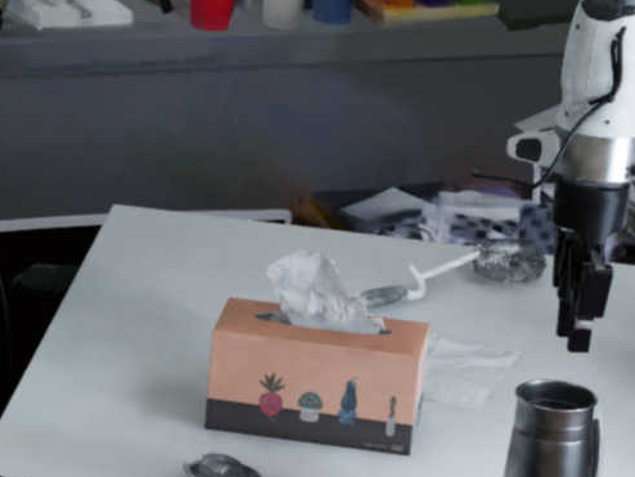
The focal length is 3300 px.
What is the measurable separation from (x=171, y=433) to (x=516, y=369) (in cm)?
50.7

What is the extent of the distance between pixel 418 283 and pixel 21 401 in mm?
672

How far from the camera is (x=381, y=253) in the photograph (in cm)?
439.2

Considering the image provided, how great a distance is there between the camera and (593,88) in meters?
3.218

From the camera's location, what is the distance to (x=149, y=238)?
4.366m

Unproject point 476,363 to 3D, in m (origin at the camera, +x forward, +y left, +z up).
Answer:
(4.024, -0.194, -0.152)

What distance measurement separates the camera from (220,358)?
146.46 inches

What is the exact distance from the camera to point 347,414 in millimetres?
3721

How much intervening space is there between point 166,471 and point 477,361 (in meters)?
0.551

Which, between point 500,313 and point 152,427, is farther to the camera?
point 500,313

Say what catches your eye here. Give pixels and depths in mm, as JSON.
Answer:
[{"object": "cleaning brush", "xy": [505, 269], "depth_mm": 4290}, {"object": "pink tissue box", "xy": [327, 378], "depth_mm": 3711}, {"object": "grey disc", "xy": [214, 468], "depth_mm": 3586}, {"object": "white tissue", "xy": [469, 365], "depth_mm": 4019}, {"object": "steel jug", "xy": [573, 455], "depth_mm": 3290}]

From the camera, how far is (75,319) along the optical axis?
13.289ft

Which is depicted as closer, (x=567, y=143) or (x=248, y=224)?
(x=567, y=143)

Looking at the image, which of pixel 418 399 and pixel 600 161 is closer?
pixel 600 161

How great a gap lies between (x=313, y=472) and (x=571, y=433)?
0.461m

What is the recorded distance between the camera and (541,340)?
4130mm

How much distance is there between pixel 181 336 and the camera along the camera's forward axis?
402.8 centimetres

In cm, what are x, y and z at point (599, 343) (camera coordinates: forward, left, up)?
(413.6, -35.4, -13.2)
